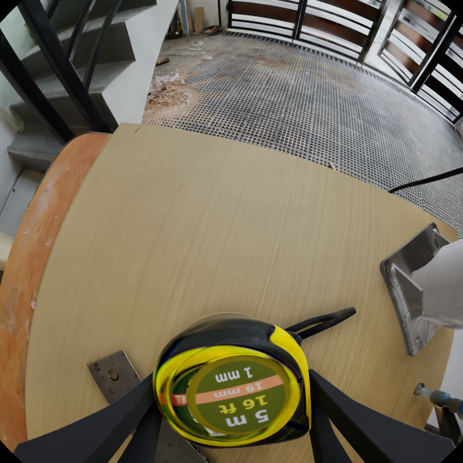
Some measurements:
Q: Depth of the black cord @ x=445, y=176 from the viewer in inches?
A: 5.9 inches
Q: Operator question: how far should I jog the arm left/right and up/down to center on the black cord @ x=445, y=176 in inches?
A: 9.4 inches to the right, 4.6 inches up
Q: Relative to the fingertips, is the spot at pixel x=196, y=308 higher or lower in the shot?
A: higher
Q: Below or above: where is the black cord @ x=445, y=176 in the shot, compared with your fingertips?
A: above
